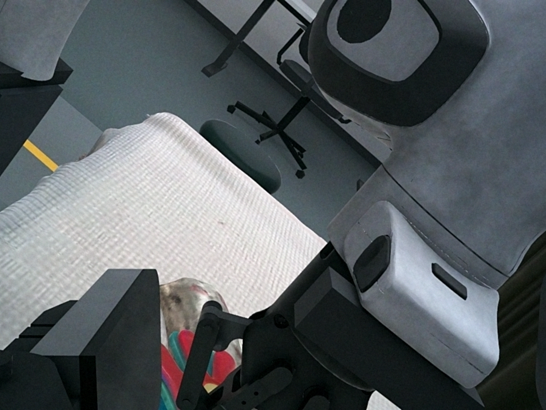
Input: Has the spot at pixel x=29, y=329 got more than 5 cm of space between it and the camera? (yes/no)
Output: Yes
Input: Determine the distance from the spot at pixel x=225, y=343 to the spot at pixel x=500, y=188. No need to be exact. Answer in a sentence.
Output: Taking depth into account, the spot at pixel x=225, y=343 and the spot at pixel x=500, y=188 are 17 cm apart.
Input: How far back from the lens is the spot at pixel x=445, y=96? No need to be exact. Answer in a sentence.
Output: The spot at pixel x=445, y=96 is at a depth of 33 cm.
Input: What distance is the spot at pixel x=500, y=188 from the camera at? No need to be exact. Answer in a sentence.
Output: Looking through the camera, the spot at pixel x=500, y=188 is about 32 cm away.
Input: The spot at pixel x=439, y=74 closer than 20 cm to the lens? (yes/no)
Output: No
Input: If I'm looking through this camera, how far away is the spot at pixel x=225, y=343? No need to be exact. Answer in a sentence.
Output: The depth of the spot at pixel x=225, y=343 is 38 cm.
